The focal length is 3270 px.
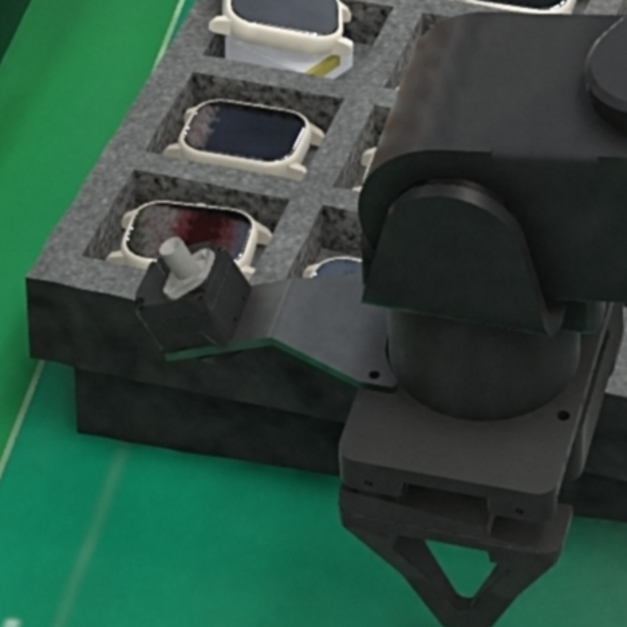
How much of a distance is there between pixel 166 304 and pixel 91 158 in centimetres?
36.8

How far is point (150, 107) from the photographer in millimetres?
1239

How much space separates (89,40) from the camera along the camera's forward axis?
55.53 inches

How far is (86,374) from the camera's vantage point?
3.884ft

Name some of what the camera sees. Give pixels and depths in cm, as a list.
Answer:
- watch [287, 22]: 127.4 cm

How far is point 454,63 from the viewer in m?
0.905

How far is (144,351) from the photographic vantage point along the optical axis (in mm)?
1159

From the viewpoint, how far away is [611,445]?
1.121 meters

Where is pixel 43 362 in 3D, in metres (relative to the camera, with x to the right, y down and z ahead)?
(-0.102, 0.018, 1.236)

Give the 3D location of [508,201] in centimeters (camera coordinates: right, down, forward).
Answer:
(5.3, -3.0, 88.7)

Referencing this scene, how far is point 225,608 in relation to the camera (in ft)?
3.709

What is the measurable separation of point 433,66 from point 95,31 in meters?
0.526

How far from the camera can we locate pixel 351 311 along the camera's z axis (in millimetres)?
985
